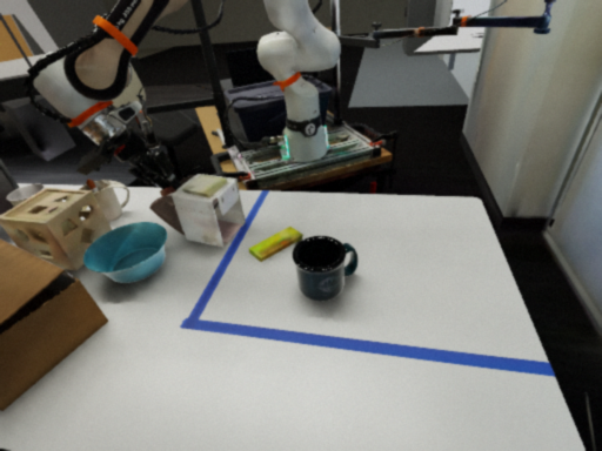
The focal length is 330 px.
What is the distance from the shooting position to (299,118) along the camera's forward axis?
42.68 inches

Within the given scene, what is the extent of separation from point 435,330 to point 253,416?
0.339 meters

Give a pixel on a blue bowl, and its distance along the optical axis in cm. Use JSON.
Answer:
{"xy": [146, 250], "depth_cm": 84.5}

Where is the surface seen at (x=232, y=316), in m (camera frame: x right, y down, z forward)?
(-0.135, 0.179, 0.655)

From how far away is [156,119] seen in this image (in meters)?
2.438

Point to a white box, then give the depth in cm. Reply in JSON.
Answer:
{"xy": [209, 220], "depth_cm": 78.5}

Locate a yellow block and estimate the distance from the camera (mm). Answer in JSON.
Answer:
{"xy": [289, 233], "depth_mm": 835}

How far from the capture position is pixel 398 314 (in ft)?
2.055

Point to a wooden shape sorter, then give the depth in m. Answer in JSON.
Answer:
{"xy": [41, 201], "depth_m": 0.819}

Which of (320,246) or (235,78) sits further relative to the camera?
(235,78)

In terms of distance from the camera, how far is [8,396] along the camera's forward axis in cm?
54.1

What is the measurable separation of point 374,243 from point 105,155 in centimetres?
61.0

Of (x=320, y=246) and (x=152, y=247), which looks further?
(x=152, y=247)

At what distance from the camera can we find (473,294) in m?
0.649

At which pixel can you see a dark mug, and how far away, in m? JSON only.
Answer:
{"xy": [315, 254], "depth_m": 0.705}

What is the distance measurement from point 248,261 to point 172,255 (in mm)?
201

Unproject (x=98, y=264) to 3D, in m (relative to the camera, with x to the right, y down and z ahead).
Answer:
(-0.461, 0.089, 0.756)

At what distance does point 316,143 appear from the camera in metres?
1.143

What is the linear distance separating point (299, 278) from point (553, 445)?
0.441 m

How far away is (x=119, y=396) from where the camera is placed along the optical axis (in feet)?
1.779

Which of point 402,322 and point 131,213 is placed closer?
point 402,322

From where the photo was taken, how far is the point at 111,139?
73.6 cm
